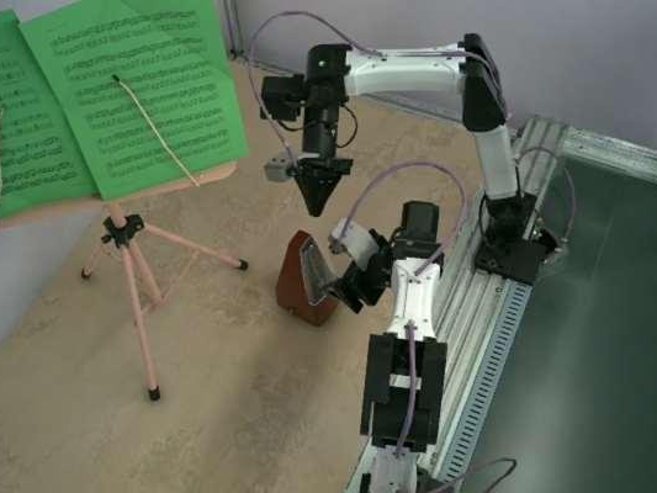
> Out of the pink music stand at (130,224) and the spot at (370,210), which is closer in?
the pink music stand at (130,224)
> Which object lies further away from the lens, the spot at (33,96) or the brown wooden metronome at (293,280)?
the brown wooden metronome at (293,280)
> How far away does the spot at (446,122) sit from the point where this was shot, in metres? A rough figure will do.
1.7 m
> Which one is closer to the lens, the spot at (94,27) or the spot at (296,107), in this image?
the spot at (94,27)
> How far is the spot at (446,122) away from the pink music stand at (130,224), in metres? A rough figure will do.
0.8 m
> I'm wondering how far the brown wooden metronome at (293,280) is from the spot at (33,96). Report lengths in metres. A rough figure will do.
0.6 m
